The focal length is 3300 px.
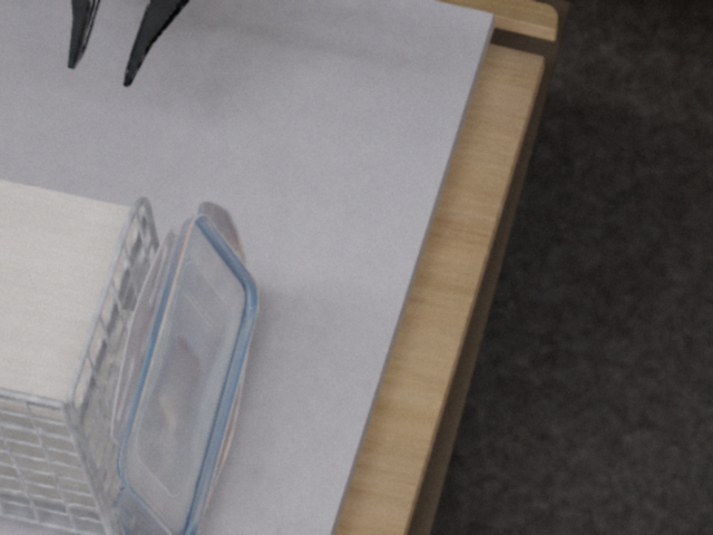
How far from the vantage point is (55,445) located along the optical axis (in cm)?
221.4

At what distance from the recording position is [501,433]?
285.8 centimetres

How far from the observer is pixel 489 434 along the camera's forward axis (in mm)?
2858

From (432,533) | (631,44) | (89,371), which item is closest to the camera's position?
(89,371)

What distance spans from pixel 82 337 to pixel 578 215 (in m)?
0.976

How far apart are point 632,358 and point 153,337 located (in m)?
0.863

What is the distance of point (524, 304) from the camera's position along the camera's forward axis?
2908 mm

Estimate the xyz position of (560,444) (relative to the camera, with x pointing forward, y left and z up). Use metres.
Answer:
(2.851, -0.176, -0.152)

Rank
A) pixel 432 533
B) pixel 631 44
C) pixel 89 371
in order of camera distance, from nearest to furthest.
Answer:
pixel 89 371 < pixel 432 533 < pixel 631 44

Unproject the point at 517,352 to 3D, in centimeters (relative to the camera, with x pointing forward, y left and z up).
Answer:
(288.9, -14.1, -7.5)

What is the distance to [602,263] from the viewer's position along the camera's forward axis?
2.922 meters

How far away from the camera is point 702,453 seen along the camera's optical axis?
2.842 metres

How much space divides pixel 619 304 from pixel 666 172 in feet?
0.451

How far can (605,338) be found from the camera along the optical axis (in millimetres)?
2891

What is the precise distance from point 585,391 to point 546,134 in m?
0.254

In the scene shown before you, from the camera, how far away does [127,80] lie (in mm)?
2234

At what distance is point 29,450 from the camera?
7.262 feet

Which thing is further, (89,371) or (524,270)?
(524,270)

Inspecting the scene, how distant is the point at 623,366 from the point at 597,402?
4.1 centimetres

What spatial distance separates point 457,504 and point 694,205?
0.353 meters

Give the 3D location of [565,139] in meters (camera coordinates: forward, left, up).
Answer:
(2.975, -0.188, 0.115)

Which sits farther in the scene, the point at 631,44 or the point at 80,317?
the point at 631,44
